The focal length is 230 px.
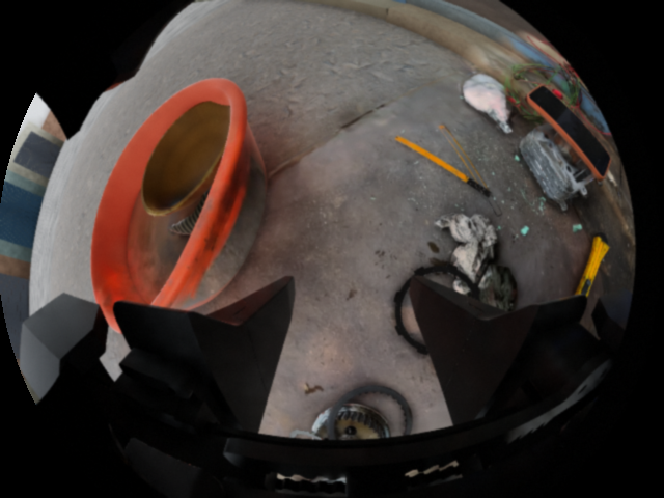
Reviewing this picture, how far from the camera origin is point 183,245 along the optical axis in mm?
343

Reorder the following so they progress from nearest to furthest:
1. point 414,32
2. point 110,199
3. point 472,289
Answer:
1. point 472,289
2. point 110,199
3. point 414,32

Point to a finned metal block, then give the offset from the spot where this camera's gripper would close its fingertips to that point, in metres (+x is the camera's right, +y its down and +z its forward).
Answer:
(561, 177), offset (0.327, -0.123, 0.095)

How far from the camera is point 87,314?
28 millimetres

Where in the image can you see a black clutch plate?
(403,292)

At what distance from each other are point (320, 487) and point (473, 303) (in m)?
0.07

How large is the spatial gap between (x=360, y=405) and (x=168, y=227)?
0.45 metres

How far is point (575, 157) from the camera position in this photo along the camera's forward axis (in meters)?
0.18

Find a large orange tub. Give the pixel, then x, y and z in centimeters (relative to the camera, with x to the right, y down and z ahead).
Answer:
(161,185), at (-34.8, -13.0, 36.8)

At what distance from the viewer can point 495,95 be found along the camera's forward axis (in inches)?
11.32

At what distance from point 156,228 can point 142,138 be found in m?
0.24

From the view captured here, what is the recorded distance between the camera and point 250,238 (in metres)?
0.34

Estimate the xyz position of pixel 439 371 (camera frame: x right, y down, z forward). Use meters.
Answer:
(0.042, 0.048, 0.075)

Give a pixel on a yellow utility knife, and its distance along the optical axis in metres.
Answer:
[591, 265], 0.202 metres

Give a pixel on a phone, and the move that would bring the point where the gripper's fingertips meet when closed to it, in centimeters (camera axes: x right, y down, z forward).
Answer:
(552, 110), offset (31.4, -22.2, 7.0)

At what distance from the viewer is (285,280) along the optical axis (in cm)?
10.0

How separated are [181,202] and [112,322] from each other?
225 mm

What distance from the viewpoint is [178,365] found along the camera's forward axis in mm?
40

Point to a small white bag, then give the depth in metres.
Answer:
(494, 94), 0.288 metres

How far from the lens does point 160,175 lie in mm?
373

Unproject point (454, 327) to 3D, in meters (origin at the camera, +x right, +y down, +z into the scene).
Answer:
(0.042, 0.027, 0.068)

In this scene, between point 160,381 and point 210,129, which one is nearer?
point 160,381

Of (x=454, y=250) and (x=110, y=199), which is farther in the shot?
(x=110, y=199)
